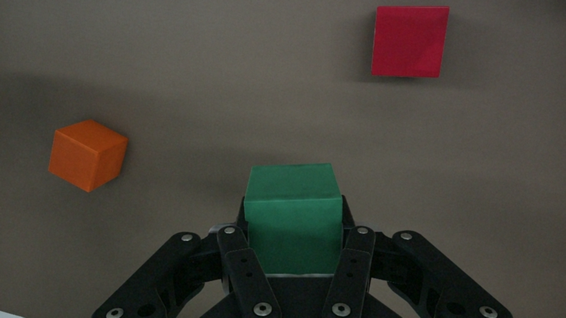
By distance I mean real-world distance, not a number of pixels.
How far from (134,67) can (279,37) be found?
15.5 centimetres

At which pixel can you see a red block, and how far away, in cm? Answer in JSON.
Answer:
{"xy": [401, 28], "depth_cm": 26.2}

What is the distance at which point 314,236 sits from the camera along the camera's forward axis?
0.19 meters

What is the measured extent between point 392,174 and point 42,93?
384 millimetres

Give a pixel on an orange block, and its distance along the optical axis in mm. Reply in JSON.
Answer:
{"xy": [100, 157], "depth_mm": 365}

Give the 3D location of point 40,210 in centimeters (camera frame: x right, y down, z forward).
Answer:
(-30.8, 6.5, 46.8)

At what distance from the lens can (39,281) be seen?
0.51m

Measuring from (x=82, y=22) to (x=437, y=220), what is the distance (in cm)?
40.0

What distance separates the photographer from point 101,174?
38.3 cm

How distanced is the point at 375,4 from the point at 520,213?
0.743 feet

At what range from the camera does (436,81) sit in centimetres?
31.4

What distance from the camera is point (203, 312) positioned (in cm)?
46.1

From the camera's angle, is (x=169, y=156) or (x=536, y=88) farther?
(x=169, y=156)

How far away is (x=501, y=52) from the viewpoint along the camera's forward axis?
11.65 inches

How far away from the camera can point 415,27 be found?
0.26 metres

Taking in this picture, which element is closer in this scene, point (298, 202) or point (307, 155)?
point (298, 202)

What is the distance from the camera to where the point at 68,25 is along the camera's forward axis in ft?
1.23

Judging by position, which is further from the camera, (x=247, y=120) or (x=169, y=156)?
(x=169, y=156)

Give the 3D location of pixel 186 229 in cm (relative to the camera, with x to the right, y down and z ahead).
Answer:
(-11.1, 8.2, 42.6)
